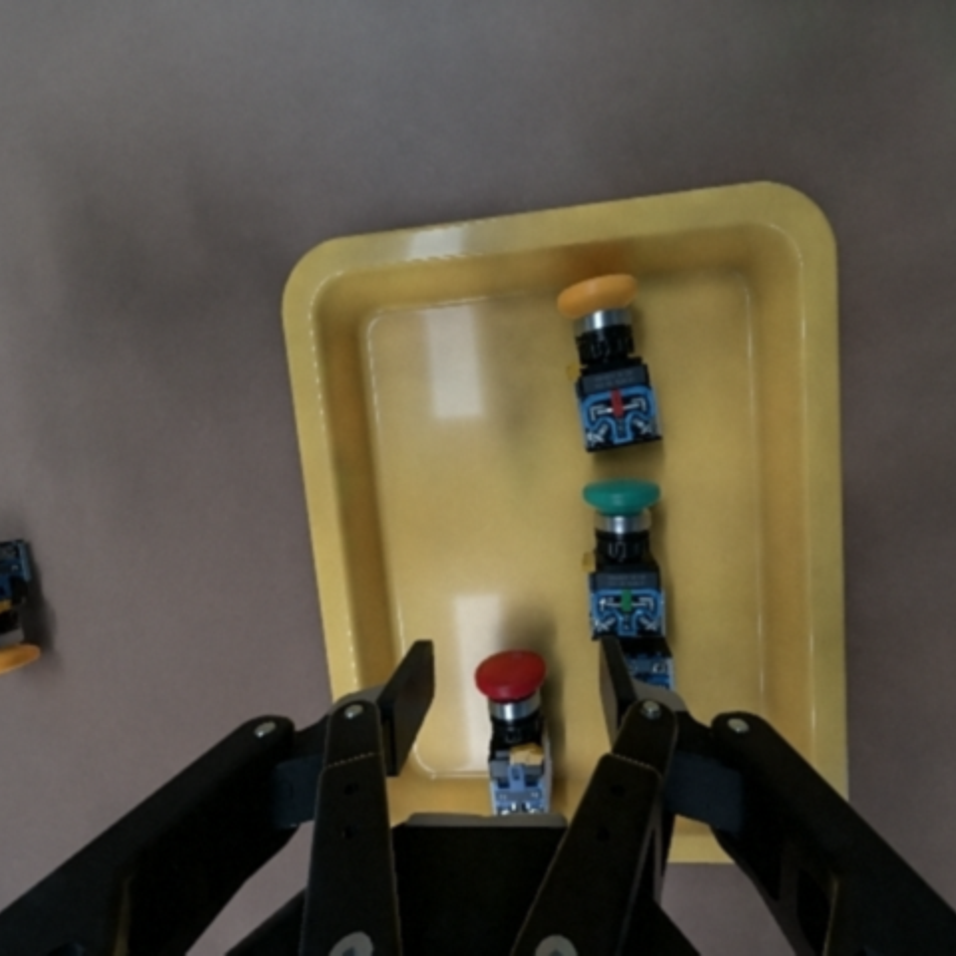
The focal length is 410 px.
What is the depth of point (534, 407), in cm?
22.7
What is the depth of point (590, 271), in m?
0.21
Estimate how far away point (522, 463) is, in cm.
23.1
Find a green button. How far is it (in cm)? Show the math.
Pixel: (630, 570)
Edge pixels: (619, 478), (625, 640)
Apparent size = √((625 − 619)² + (640 − 478)²) = 162 px
Actual size ≈ 8.1 cm
Depth = focal length × actual size ÷ apparent size = 410 × 8.1 ÷ 162 = 20.5 cm
